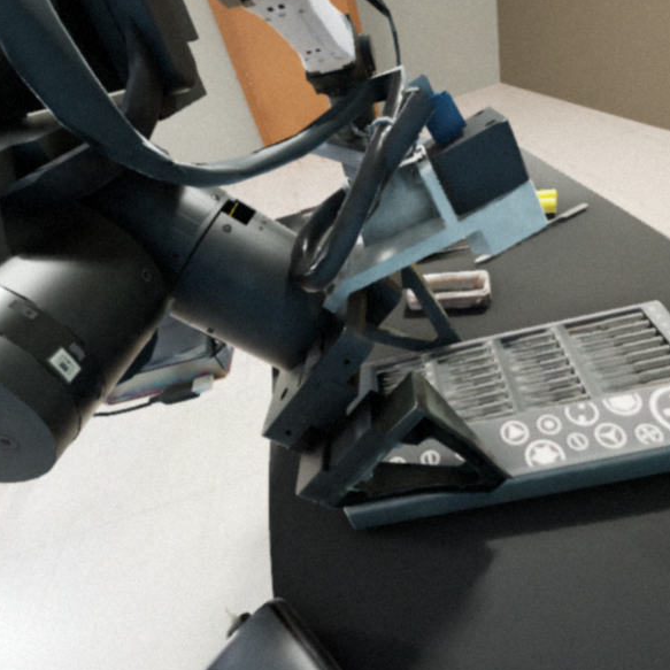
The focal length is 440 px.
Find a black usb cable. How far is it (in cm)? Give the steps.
Location: (179, 390)
Edge pixels: (104, 415), (213, 382)
Size in pixels = √((213 - 104)² + (415 - 382)²) = 114 px
True size ≈ 8.7 cm
Depth = focal length × true size / size in pixels = 440 × 8.7 / 114 = 33.6 cm
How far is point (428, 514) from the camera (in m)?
0.214
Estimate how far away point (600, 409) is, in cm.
21.5
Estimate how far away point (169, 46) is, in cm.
12.6
